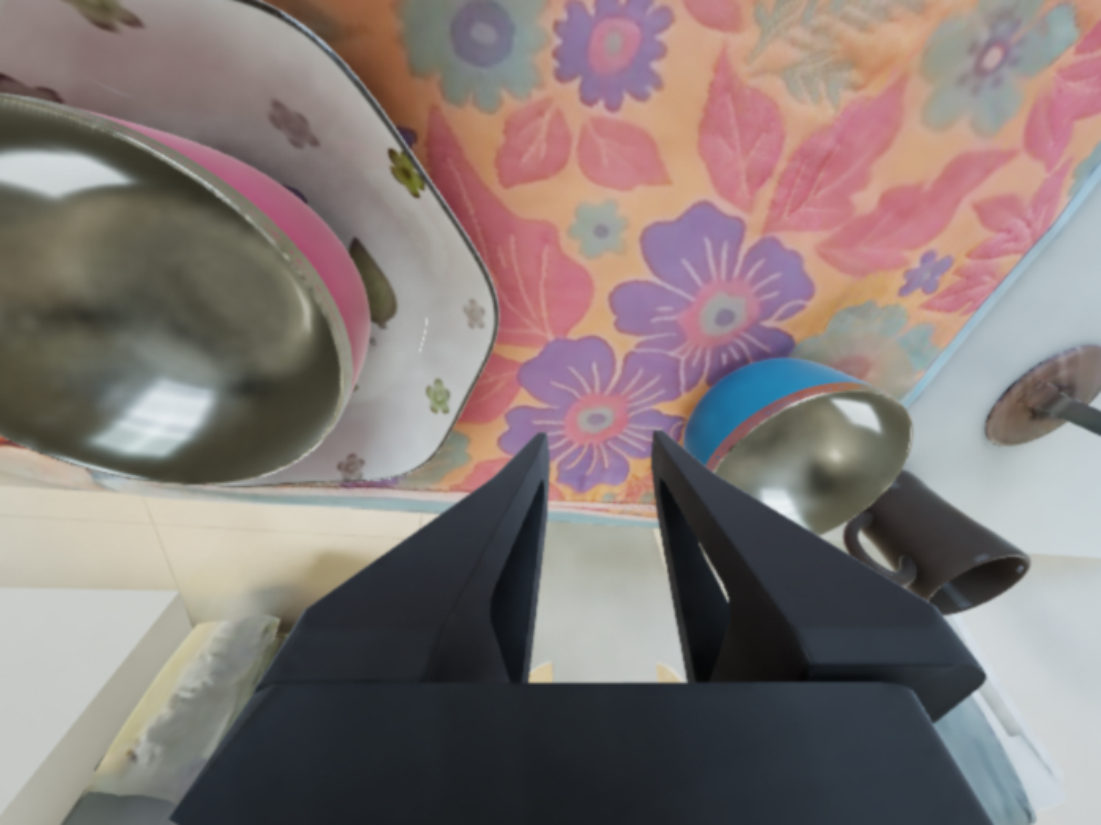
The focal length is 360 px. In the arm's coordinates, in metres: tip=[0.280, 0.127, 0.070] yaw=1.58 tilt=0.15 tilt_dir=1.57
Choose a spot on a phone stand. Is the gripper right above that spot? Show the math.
Phone stand: at (1032, 396)
Spot straight below the gripper: (567, 326)
Error right in the picture ~ 0.368 m
Error up in the picture ~ -0.094 m
Picture right, in the arm's axes = (cos(yaw), sin(yaw)) = (cos(1.58), sin(1.58)) = (-0.009, 1.000)
Picture up, in the arm's axes = (-sin(yaw), cos(yaw)) = (-1.000, -0.009)
Move = error right * picture right + error up * picture up = 0.368 * (-0.009, 1.000) + (-0.094) * (-1.000, -0.009) = (0.091, 0.369) m
Goal = tip + move = (0.280, 0.127) + (0.091, 0.369) = (0.371, 0.496) m
Distance to move = sqrt(0.091**2 + 0.369**2) = 0.380 m
Lined up (within 0.02 m)? 0.380 >= 0.02, so no
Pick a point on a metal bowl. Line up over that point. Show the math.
Metal bowl: at (171, 286)
Spot straight below the gripper: (567, 326)
Error right in the picture ~ -0.162 m
Error up in the picture ~ 0.041 m
Picture right, in the arm's axes = (cos(yaw), sin(yaw)) = (cos(1.58), sin(1.58)) = (-0.009, 1.000)
Picture up, in the arm's axes = (-sin(yaw), cos(yaw)) = (-1.000, -0.009)
Move = error right * picture right + error up * picture up = -0.162 * (-0.009, 1.000) + 0.041 * (-1.000, -0.009) = (-0.040, -0.162) m
Goal = tip + move = (0.280, 0.127) + (-0.040, -0.162) = (0.240, -0.035) m
Distance to move = sqrt((-0.040)**2 + (-0.162)**2) = 0.167 m
Lined up before the move (within 0.02 m)? 0.167 >= 0.02, so no
